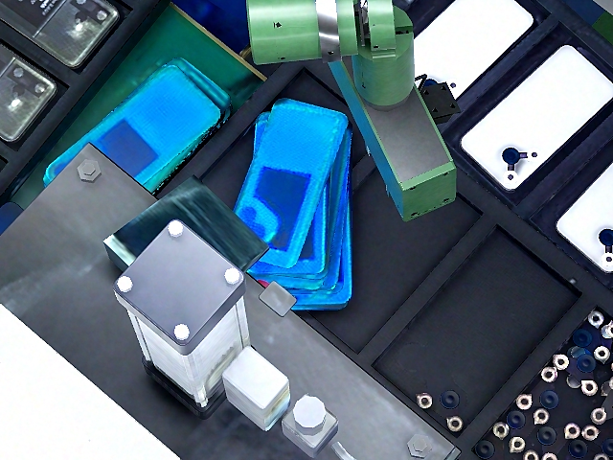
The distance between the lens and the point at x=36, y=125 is 184 cm.
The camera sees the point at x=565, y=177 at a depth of 191 cm.
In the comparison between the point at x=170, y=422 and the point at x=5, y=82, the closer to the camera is the point at x=170, y=422.
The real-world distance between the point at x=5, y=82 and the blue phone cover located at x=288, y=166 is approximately 28 cm.
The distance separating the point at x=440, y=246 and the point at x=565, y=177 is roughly 18 cm.
